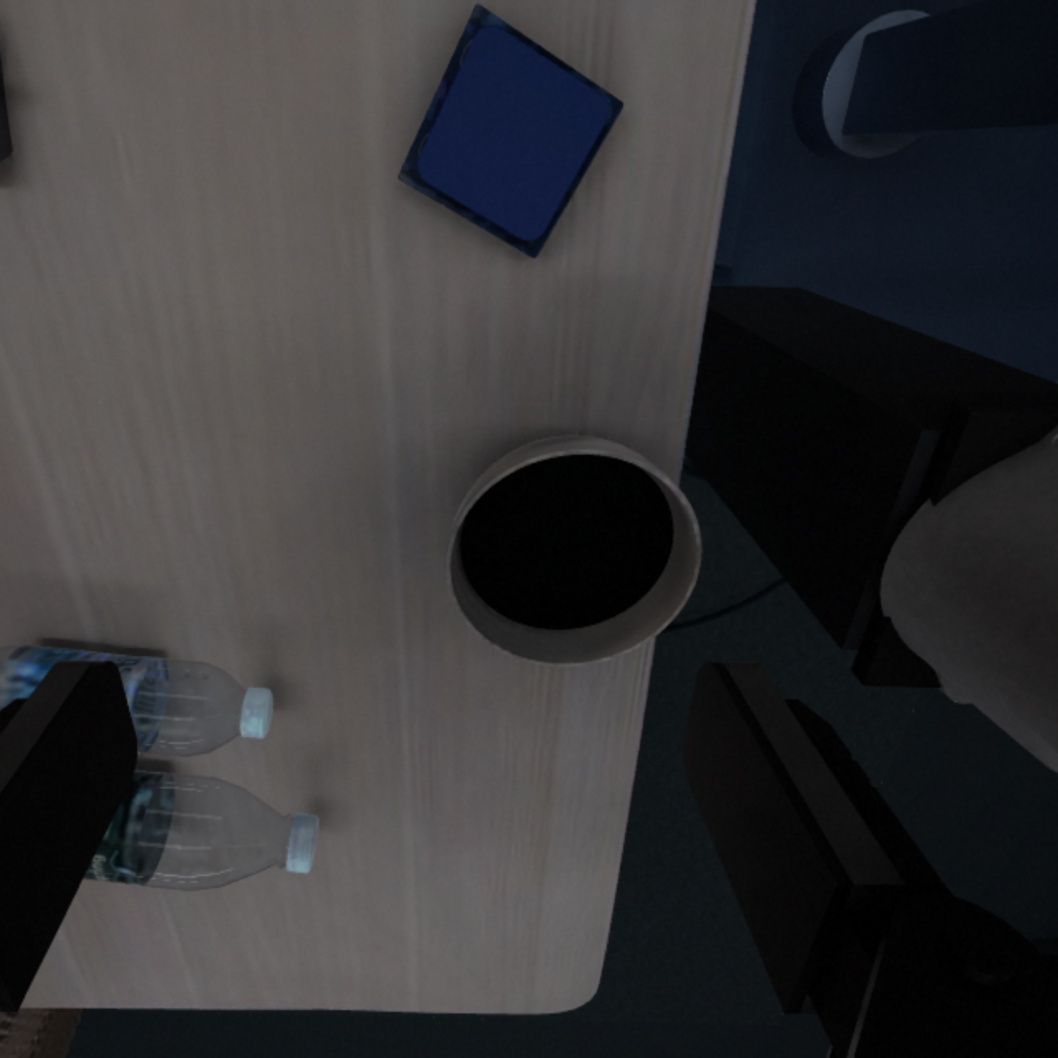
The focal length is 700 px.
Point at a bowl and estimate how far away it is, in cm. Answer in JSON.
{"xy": [544, 582], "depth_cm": 35.7}
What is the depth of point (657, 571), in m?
0.352
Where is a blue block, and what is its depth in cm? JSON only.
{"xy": [495, 147], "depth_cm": 26.1}
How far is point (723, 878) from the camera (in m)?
1.592
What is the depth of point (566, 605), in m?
0.363
